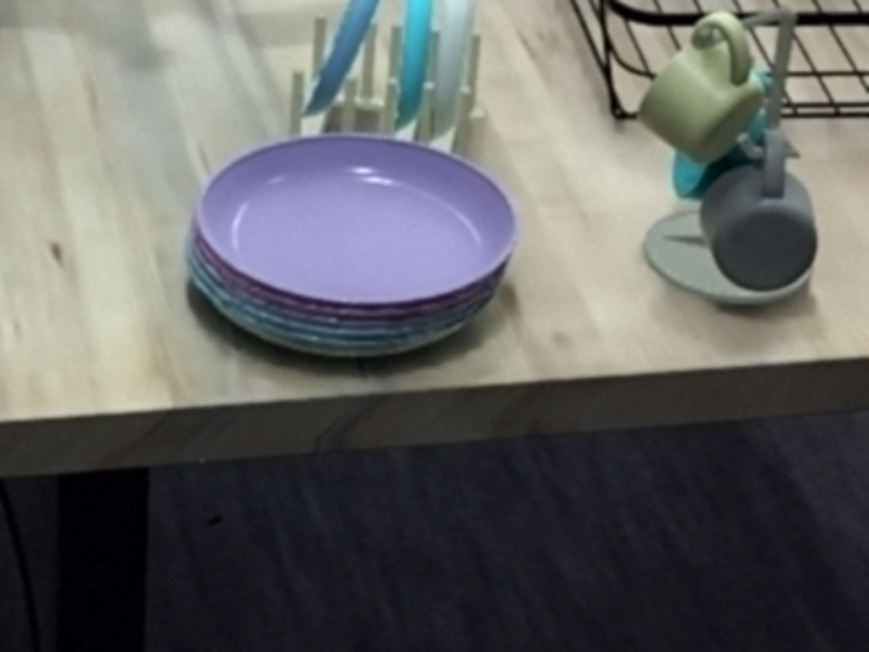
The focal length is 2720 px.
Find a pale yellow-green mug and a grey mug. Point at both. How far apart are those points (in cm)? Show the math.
Pale yellow-green mug: pixel (695, 83), depth ≈ 143.9 cm
Grey mug: pixel (765, 217), depth ≈ 145.3 cm
Gap in the image plane ≈ 8.2 cm
Depth gap = 145.3 - 143.9 = 1.4 cm
Total distance = √(gap in the image plane² + depth gap²) = √(8.2² + 1.4²) = 8.3 cm
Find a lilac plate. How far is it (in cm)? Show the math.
Location: (345, 219)
Edge pixels: (197, 222), (518, 222)
Apparent size = 518 - 197 = 321 px
Physical size ≈ 17.4 cm
Depth = focal length · physical size / apparent size = 2720 · 17.4 / 321 = 147.4 cm
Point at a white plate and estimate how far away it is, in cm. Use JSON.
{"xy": [463, 21], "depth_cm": 155.9}
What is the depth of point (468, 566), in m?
2.626
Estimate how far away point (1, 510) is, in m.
2.666
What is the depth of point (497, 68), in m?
1.725
